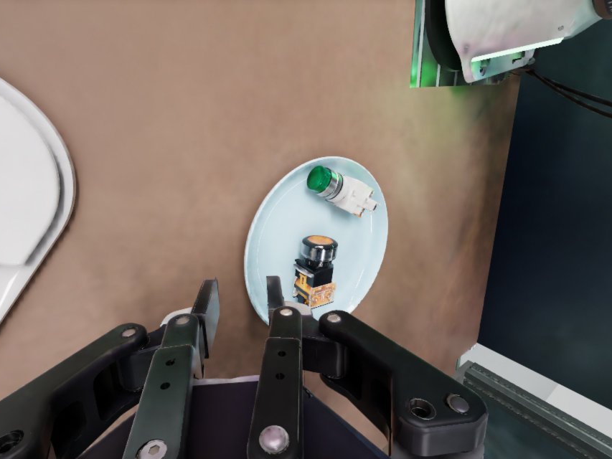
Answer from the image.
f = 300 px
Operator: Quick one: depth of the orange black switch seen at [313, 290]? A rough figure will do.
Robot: 11 in.
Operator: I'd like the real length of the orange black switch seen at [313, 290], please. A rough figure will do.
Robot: 3 in.
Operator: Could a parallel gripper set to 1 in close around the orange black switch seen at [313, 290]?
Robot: No.
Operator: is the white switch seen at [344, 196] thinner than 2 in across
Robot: Yes.
